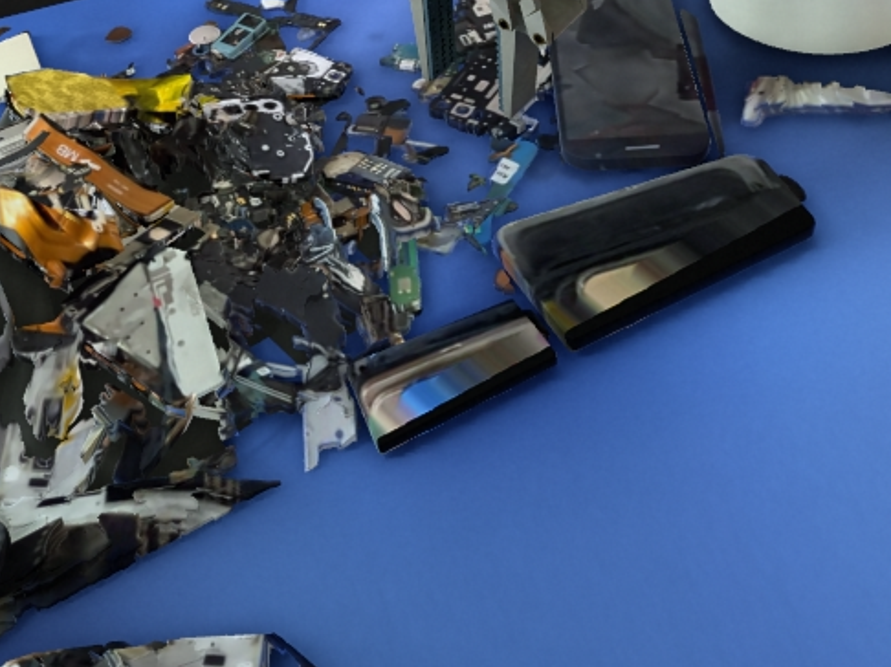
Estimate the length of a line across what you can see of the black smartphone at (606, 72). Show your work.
Real size ≈ 6.8 cm
Edge pixels: (552, 80), (689, 62)
Apparent size = √((689 − 552)² + (80 − 62)²) = 138 px
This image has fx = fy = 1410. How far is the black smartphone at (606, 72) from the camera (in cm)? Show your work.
Depth = focal length × real size ÷ apparent size = 1410 × 6.8 ÷ 138 = 69.5 cm
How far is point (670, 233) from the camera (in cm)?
62.1
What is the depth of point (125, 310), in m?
0.593
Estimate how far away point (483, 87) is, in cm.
71.2
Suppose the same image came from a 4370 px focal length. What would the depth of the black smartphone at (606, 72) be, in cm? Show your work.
Depth = focal length × real size ÷ apparent size = 4370 × 6.8 ÷ 138 = 215.3 cm
